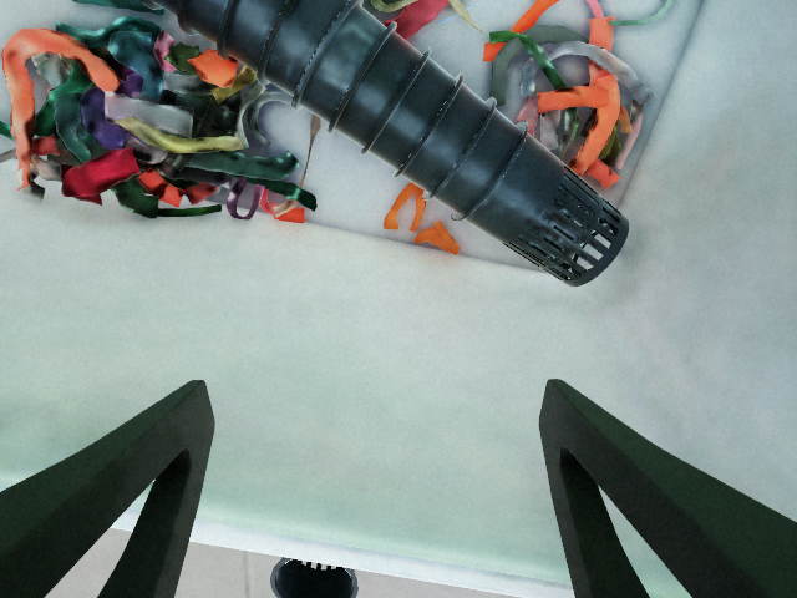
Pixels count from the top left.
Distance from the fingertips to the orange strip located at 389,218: 31 cm.
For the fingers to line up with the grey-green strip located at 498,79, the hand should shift 8 cm to the right.
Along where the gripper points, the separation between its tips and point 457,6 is 31 cm.
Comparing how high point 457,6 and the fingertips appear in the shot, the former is higher.
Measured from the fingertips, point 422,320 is 19 cm away.
